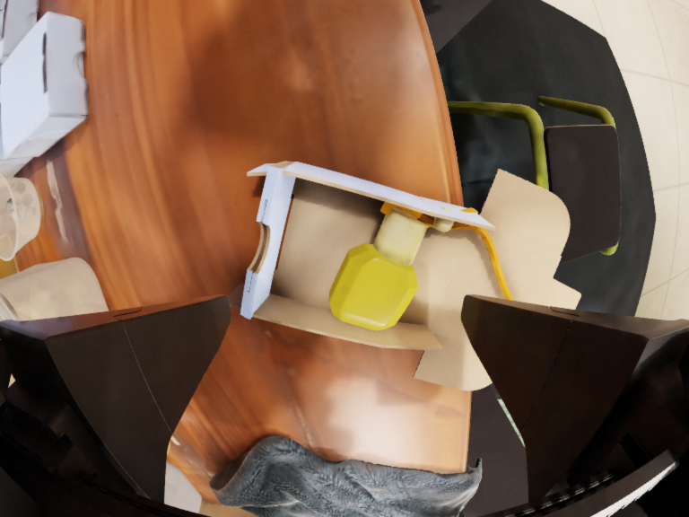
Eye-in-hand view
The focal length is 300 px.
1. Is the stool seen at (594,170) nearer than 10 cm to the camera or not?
No.
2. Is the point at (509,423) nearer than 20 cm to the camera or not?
No.
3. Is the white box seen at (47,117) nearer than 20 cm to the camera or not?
Yes.
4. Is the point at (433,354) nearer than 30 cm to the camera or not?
Yes.
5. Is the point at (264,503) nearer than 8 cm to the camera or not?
No.
